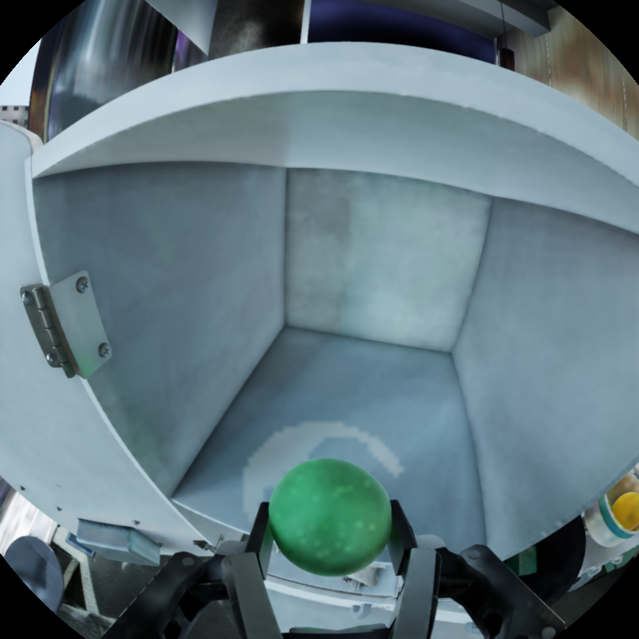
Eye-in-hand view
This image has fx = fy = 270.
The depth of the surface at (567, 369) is 11 centimeters.
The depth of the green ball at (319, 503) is 9 centimeters.
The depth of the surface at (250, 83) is 3 centimeters.
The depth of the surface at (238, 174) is 19 centimeters.
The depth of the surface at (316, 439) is 22 centimeters.
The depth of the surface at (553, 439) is 11 centimeters.
